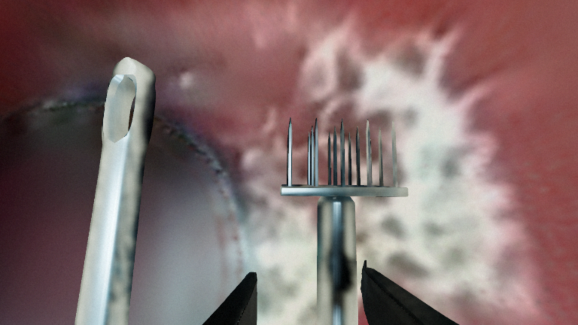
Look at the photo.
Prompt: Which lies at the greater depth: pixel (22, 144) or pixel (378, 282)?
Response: Pixel (22, 144)

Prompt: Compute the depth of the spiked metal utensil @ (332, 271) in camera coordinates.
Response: 83 mm

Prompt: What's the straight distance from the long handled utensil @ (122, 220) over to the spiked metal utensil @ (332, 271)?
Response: 96 mm

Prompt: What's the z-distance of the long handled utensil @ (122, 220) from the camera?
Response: 86 mm

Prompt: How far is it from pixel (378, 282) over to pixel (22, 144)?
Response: 192 mm

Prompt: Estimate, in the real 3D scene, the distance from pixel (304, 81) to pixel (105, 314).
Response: 142 mm

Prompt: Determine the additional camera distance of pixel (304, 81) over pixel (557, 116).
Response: 46 mm

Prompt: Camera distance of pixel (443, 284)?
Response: 94 mm

